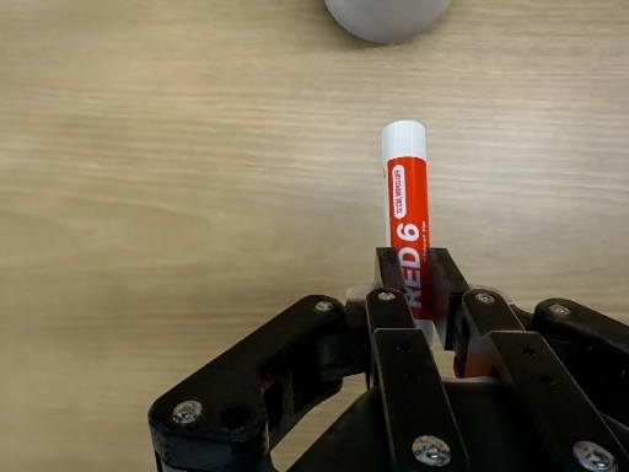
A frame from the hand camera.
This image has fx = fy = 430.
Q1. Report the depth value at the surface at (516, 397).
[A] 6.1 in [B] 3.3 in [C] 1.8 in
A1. [B]

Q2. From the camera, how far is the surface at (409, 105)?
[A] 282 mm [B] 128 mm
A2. [A]

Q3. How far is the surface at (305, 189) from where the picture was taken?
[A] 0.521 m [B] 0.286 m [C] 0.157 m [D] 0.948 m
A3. [B]

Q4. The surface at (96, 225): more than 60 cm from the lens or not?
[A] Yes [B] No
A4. [B]

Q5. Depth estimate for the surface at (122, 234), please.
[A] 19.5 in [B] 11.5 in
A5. [B]

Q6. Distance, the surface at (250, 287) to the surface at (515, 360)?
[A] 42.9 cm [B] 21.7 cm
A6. [B]

